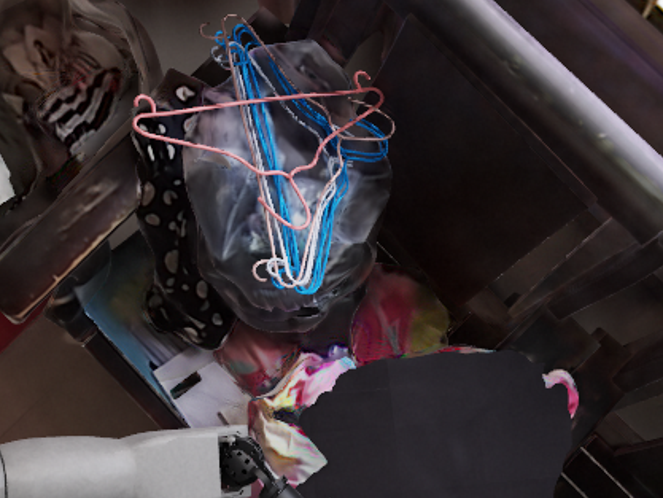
Q: How far is the spot at x=589, y=462 from where the picture was taken? Give it in meters.
A: 1.86
Q: camera to the spot at x=124, y=86 distance pls
Give it in meters.
A: 1.77
Q: Depth reading at the spot at x=193, y=284? Give it in meters.
A: 1.70
Q: How far away from the viewer does the spot at x=542, y=427 sit? Give it in meters.
A: 1.53
